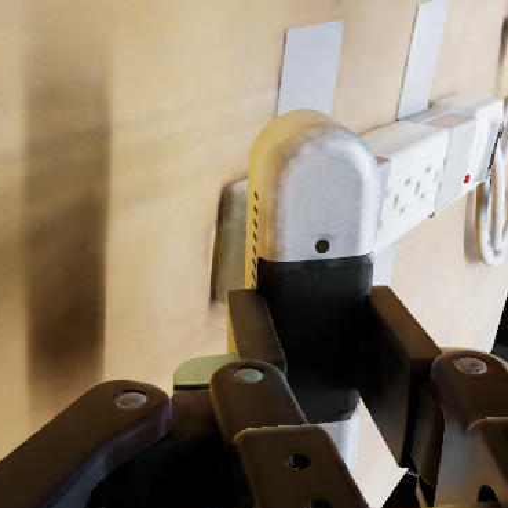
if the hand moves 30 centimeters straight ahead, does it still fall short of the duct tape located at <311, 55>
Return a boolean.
False
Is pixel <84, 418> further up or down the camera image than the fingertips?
Down.
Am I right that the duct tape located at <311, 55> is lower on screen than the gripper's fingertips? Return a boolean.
False.
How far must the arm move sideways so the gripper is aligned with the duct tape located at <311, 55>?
2.5 centimeters right.
